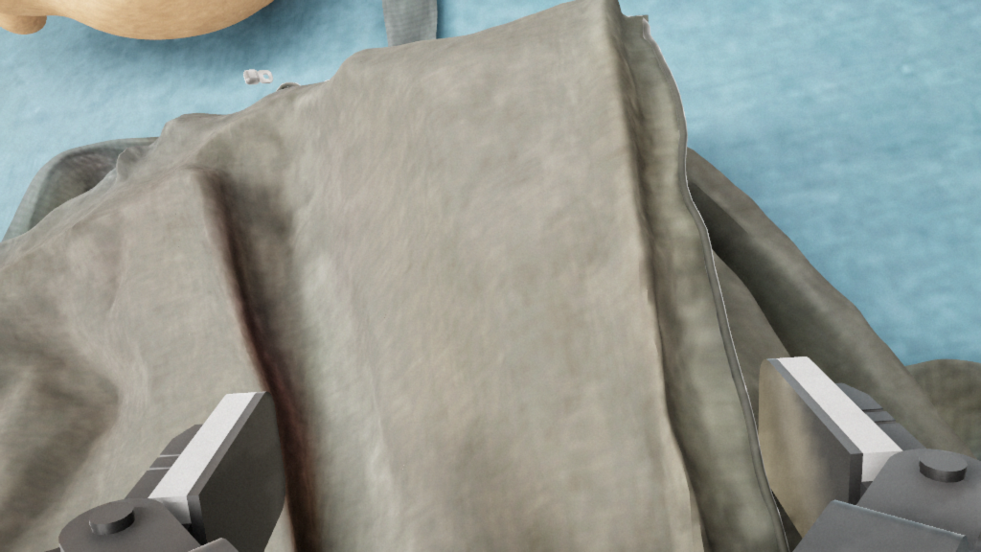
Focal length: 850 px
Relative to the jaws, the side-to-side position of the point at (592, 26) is 1.6 cm right.
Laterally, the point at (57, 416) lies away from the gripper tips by 14.9 cm left.
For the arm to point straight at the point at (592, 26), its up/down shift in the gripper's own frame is 6.7 cm up.
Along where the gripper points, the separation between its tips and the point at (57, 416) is 11.9 cm.
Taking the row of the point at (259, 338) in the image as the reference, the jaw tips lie below it.
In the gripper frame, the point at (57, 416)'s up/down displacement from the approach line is 5.5 cm down.
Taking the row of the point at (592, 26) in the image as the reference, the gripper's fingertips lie below it.
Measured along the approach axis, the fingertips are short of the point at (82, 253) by 13.1 cm.
